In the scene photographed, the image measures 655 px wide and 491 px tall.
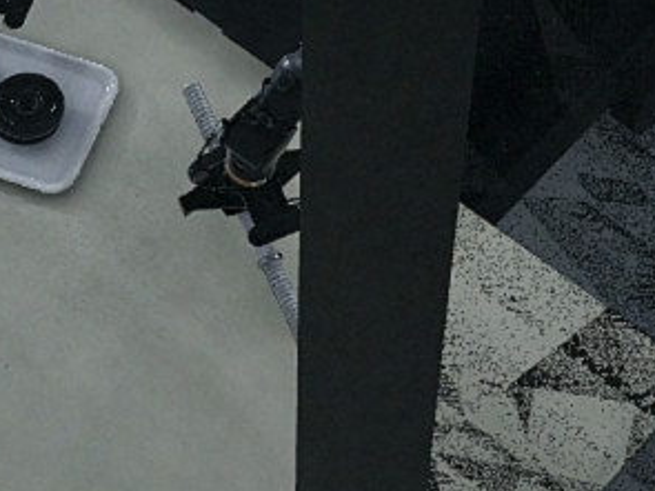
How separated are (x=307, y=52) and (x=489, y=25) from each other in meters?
2.27

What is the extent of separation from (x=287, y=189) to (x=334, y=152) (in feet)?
5.51

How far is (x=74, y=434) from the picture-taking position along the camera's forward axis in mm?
3466

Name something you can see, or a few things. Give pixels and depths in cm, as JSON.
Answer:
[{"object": "black weight plate", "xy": [47, 103], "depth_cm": 365.9}]

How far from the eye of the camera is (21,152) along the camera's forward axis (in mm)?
3654

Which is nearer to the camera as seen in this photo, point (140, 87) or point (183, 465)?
point (183, 465)

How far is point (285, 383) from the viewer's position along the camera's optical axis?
350.5cm

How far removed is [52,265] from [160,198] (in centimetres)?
16.1

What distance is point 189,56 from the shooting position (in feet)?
12.25

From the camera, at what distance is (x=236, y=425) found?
136.83 inches

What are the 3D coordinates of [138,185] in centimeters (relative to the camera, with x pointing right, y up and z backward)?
(-23.4, 7.4, -363.8)

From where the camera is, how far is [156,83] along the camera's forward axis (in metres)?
3.71

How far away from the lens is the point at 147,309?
11.650 feet

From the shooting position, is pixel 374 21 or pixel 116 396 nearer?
pixel 374 21

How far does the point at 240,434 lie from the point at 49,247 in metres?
0.34

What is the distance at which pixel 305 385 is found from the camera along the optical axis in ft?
7.49

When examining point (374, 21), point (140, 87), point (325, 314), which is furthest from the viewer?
point (140, 87)

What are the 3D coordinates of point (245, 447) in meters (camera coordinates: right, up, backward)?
(-0.097, -0.238, -3.461)
